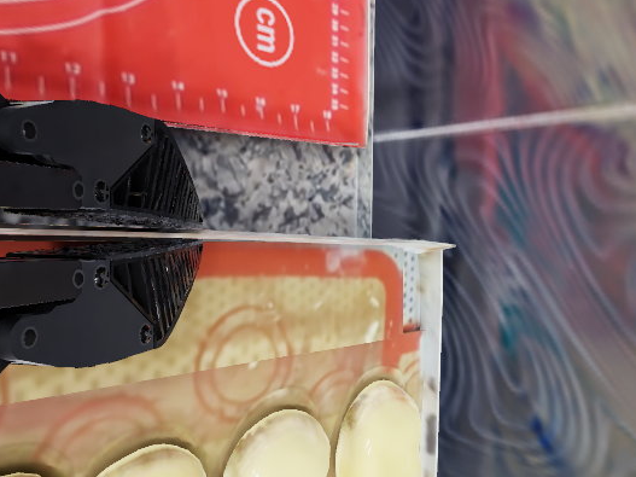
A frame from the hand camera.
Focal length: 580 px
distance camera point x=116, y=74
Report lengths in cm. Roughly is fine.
28 centimeters from the camera.
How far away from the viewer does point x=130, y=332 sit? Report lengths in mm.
146 millimeters from the camera.
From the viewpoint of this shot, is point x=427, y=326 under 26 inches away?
Yes
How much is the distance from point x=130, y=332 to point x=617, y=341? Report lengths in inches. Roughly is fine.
My estimate is 11 inches.
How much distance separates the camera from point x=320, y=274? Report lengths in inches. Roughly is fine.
Depth: 10 inches.
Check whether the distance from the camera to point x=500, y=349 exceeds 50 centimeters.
No
